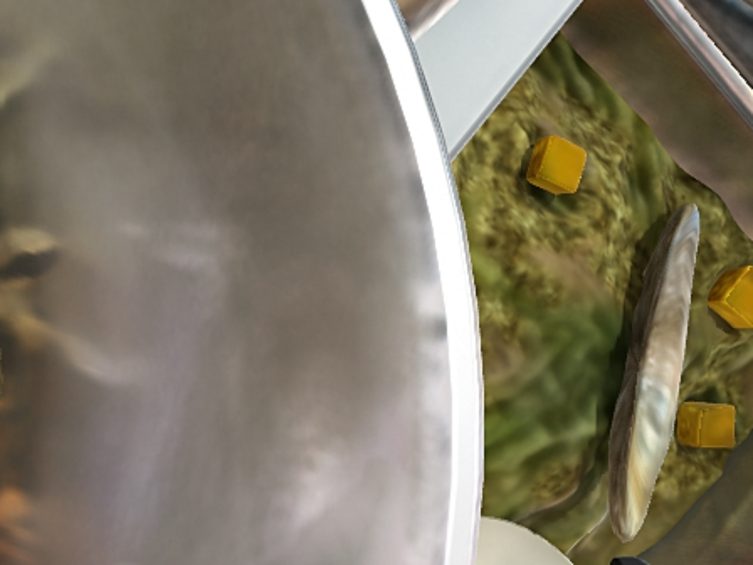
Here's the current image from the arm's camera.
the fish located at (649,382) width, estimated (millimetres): 20
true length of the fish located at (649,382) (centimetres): 13.4
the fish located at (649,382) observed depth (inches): 13.8
